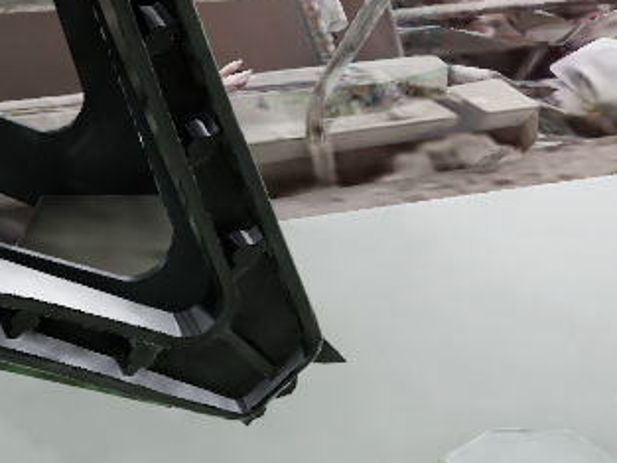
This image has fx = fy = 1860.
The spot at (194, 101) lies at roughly 0.190 metres from the camera.
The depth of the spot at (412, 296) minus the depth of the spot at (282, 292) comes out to 0.092 metres.
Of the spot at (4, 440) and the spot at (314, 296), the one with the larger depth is the spot at (314, 296).
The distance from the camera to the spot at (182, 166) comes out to 0.184 metres.
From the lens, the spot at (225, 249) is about 0.198 metres away.
